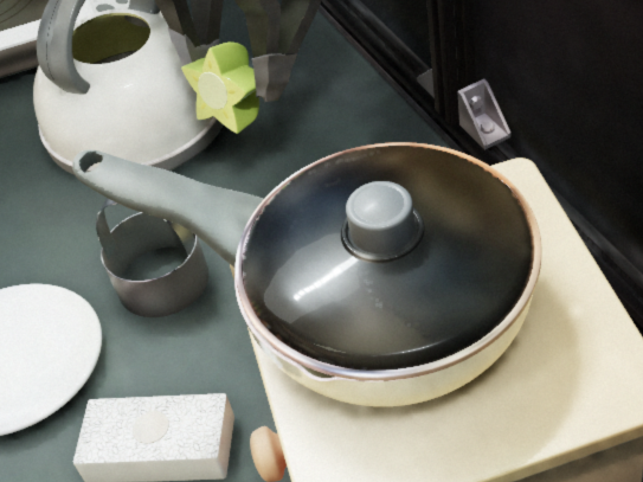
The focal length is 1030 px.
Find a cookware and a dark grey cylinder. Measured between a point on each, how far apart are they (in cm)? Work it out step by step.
Cookware: pixel (388, 286), depth: about 38.0 cm
Dark grey cylinder: pixel (159, 233), depth: about 60.9 cm
Difference in the image plane: about 14.0 cm
Depth difference = 60.9 - 38.0 = 22.9 cm
Total distance = sqrt(difference in the image plane^2 + depth difference^2) = sqrt(14.0^2 + 22.9^2) = 26.8 cm
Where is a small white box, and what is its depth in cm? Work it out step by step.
Pixel: (198, 428)
Opposite edges: (78, 441), (232, 435)
Span in the image = sqrt((232 - 78)^2 + (441 - 435)^2) = 154 px
True span: about 7.4 cm
Distance from the camera = focal length * true span / span in the image = 1030 * 7.4 / 154 = 49.5 cm
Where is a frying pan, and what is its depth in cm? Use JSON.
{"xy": [171, 201], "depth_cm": 43.2}
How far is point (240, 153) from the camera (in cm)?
67.0
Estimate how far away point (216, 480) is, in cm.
50.8
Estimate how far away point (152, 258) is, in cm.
61.2
